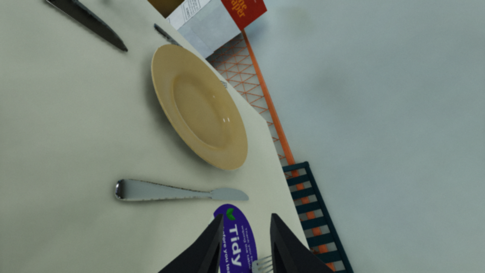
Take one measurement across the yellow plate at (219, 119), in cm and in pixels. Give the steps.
True size ≈ 21.0 cm
Edges: (159, 47), (239, 167)
Size in pixels = sqrt((239 - 159)^2 + (167 - 47)^2) = 144 px
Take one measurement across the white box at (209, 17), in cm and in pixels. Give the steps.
True size ≈ 25.2 cm
Edges: (192, 30), (225, 7)
Size in pixels = sqrt((225 - 192)^2 + (30 - 7)^2) = 40 px
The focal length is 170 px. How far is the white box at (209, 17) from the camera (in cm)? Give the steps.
Depth = focal length * true size / size in pixels = 170 * 25.2 / 40 = 107.1 cm
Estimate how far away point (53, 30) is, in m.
0.152
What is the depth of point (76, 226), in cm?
11.3
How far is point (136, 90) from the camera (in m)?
0.202
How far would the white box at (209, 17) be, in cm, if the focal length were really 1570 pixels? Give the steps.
Depth = focal length * true size / size in pixels = 1570 * 25.2 / 40 = 989.1 cm
